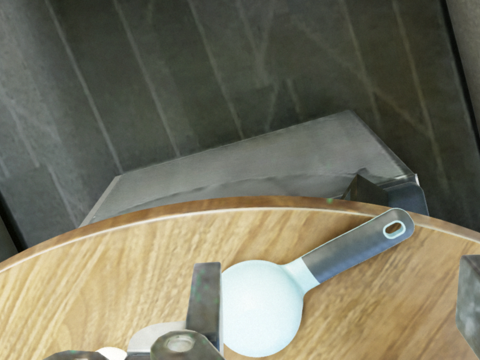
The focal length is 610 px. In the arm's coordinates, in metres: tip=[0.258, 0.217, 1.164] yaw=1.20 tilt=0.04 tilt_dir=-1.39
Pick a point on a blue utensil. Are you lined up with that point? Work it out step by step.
Blue utensil: at (252, 288)
Going straight down, the gripper lands at: (254, 20)
Gap right in the picture ≈ -0.023 m
Gap up in the picture ≈ -0.099 m
Picture right, in the arm's axes = (cos(yaw), sin(yaw)) = (cos(1.20), sin(1.20)) = (0.362, 0.932)
Picture up, in the arm's axes = (-sin(yaw), cos(yaw)) = (-0.932, 0.362)
Move = gap right × picture right + gap up × picture up = -0.023 × (0.362, 0.932) + (-0.099) × (-0.932, 0.362) = (0.084, -0.057) m
Target = tip + move = (0.258, 0.217) + (0.084, -0.057) = (0.342, 0.160) m
Distance to move = √(0.084² + (-0.057)²) = 0.102 m
Lined up (within 0.02 m)? 0.102 ≥ 0.02, so no
